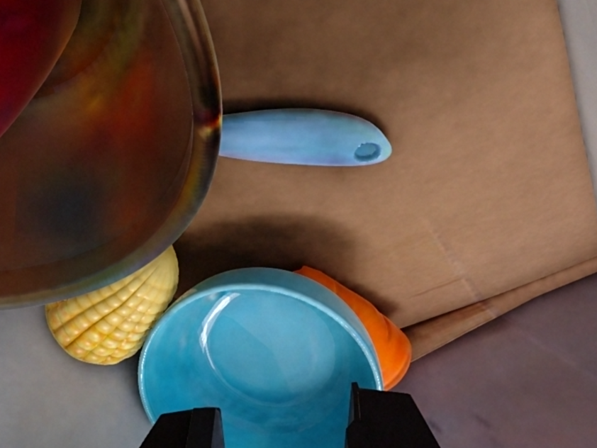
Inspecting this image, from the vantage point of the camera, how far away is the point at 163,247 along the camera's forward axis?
81mm

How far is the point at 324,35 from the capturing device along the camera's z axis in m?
0.10

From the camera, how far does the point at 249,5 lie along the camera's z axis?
0.324 feet

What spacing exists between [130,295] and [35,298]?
4.7cm

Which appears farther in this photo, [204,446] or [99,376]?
[99,376]

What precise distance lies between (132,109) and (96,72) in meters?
0.02

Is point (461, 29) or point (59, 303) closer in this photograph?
point (461, 29)

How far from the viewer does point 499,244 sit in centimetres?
17.8

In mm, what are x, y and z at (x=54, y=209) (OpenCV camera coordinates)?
(-46, -3, 97)

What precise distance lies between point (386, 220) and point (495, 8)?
0.226 ft

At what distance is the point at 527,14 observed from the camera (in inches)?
4.26

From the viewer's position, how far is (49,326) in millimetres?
141

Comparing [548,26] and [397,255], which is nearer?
[548,26]

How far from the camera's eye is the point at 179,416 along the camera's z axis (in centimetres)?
8.8

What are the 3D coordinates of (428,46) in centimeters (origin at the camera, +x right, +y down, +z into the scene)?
(2.8, -3.8, 11.1)

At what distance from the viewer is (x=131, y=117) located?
91 millimetres

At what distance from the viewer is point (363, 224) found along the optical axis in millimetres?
159

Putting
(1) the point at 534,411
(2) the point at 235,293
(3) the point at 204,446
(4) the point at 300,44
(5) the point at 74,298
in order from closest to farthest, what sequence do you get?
(3) the point at 204,446, (4) the point at 300,44, (5) the point at 74,298, (2) the point at 235,293, (1) the point at 534,411

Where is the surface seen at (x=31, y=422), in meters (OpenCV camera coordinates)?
(-0.066, 0.049, 0.124)

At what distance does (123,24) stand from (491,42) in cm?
7.5

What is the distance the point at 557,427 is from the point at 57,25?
192mm

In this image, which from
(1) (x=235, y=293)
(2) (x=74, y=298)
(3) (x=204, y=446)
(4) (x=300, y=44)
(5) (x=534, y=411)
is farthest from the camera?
(5) (x=534, y=411)

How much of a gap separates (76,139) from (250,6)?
4.2 cm
